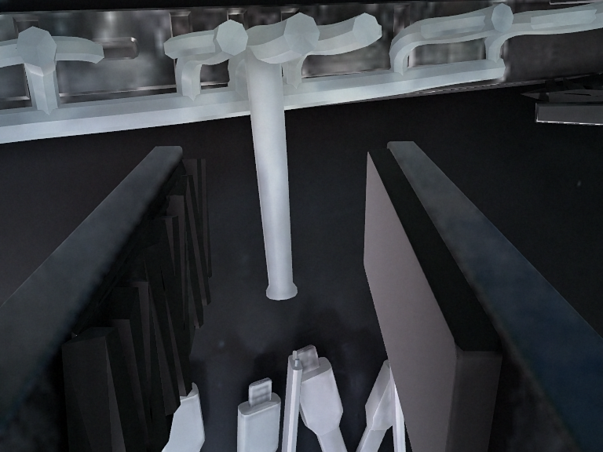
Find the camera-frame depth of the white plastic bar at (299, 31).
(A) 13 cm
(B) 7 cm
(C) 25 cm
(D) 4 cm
(B)
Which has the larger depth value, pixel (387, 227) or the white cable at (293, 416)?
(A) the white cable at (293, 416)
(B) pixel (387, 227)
(A)
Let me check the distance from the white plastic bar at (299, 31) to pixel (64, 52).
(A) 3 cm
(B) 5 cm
(A)
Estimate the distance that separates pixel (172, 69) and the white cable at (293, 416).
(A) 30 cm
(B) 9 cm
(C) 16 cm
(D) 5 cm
(B)
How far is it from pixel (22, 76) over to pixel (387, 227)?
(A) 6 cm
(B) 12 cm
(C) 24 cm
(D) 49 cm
(A)
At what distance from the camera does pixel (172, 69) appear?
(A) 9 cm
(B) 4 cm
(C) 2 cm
(A)
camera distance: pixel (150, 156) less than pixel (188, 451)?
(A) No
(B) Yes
(B)
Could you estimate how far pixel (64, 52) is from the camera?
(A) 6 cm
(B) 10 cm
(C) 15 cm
(A)
